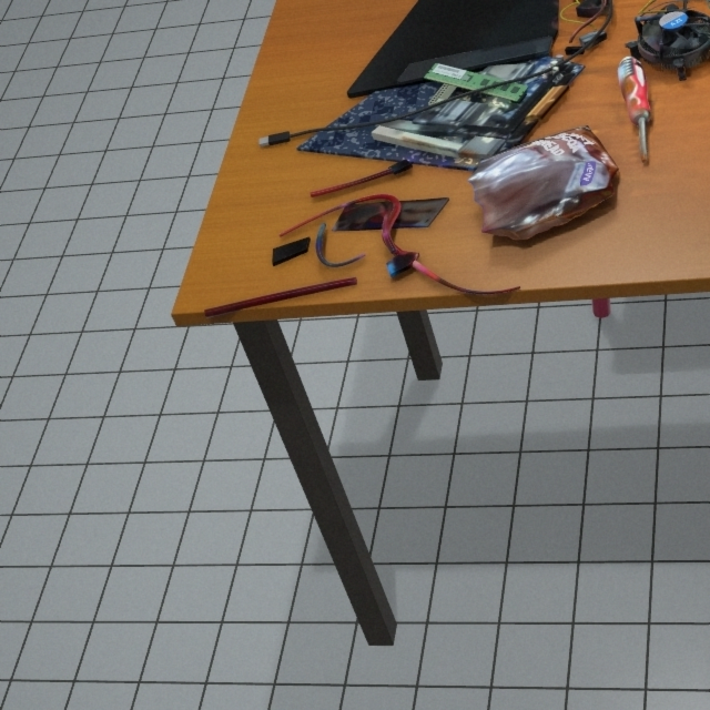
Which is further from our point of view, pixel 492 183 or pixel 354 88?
pixel 354 88

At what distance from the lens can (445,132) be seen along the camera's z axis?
196.0 cm

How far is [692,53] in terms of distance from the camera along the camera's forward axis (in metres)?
1.926

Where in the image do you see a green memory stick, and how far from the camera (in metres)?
(446, 77), 2.025 metres

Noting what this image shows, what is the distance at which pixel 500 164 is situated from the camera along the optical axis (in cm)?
185.1

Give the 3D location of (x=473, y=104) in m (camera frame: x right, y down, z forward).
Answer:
(0.145, -0.307, 1.974)

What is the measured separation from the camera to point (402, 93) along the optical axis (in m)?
2.049

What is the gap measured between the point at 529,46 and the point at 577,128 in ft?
0.607

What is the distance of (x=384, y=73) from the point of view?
208.0 centimetres

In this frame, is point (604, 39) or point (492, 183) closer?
point (492, 183)

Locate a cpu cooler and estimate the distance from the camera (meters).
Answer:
[669,33], 1.942 meters

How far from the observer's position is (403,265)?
1.808 metres

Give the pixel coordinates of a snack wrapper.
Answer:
(523, 176)

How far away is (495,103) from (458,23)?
7.44 inches

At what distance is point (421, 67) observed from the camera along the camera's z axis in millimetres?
2060

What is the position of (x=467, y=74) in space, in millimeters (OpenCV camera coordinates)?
(141, -351, 2019)

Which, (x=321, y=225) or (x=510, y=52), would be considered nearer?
(x=321, y=225)

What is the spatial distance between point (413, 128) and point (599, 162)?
0.259 m

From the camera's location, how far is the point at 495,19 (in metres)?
2.109

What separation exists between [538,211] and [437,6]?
49.8 centimetres
